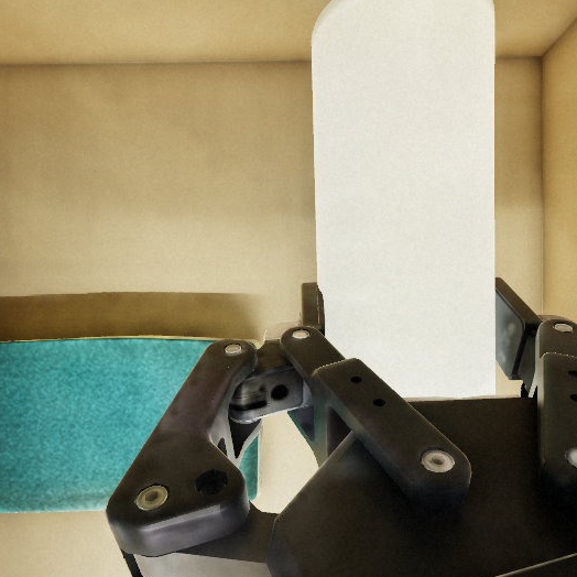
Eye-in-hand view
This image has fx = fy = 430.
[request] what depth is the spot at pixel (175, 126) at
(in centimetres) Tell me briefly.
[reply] Roughly 20.7 cm.
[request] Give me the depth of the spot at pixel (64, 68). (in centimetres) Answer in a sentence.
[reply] The spot at pixel (64, 68) sits about 21.0 cm away.
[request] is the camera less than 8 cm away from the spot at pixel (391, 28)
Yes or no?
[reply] no
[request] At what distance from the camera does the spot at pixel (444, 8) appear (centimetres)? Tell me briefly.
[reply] Roughly 12.9 cm from the viewpoint.
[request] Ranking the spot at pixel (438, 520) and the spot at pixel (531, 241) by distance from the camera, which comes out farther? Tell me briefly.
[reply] The spot at pixel (531, 241).
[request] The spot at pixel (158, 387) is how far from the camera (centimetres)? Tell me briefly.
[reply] Depth: 17.8 cm.
